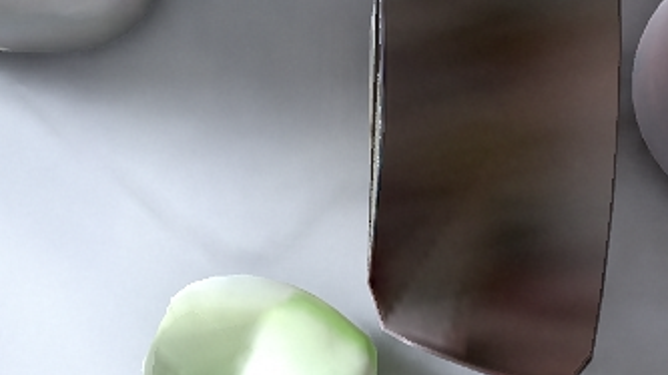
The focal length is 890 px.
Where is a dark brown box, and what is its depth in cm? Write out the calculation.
Pixel: (460, 261)
Opposite edges: (369, 129), (617, 144)
Size in pixels = √((617 − 369)² + (144 − 129)²) = 248 px
True size ≈ 4.7 cm
Distance from the camera = focal length × true size / size in pixels = 890 × 4.7 / 248 = 16.9 cm
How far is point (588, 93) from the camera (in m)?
0.166
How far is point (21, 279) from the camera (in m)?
0.277
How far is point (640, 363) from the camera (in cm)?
28.3
